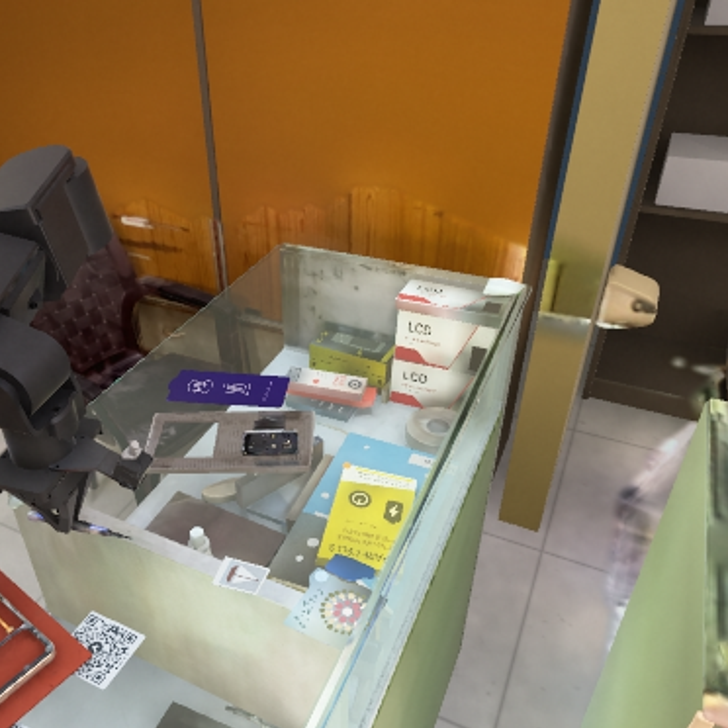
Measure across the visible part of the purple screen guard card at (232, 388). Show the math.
Physical span ≈ 16.2 cm
Edge pixels: (168, 385), (285, 392)
Apparent span = sqrt((285 - 168)^2 + (392 - 385)^2) = 117 px
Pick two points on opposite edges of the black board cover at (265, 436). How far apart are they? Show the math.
Physical span ≈ 6.6 cm
Edge pixels: (243, 439), (297, 434)
Apparent span = sqrt((297 - 243)^2 + (439 - 434)^2) = 54 px
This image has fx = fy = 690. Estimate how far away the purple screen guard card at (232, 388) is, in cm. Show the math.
Depth = focal length * physical span / apparent span = 690 * 16.2 / 117 = 95.5 cm
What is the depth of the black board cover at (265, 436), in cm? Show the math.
Depth = focal length * physical span / apparent span = 690 * 6.6 / 54 = 84.3 cm
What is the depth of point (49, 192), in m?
0.675
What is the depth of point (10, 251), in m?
0.632
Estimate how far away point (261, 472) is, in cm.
78.9
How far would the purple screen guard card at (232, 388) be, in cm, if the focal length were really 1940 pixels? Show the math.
Depth = focal length * physical span / apparent span = 1940 * 16.2 / 117 = 268.6 cm
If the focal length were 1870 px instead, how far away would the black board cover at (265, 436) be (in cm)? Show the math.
Depth = focal length * physical span / apparent span = 1870 * 6.6 / 54 = 228.6 cm
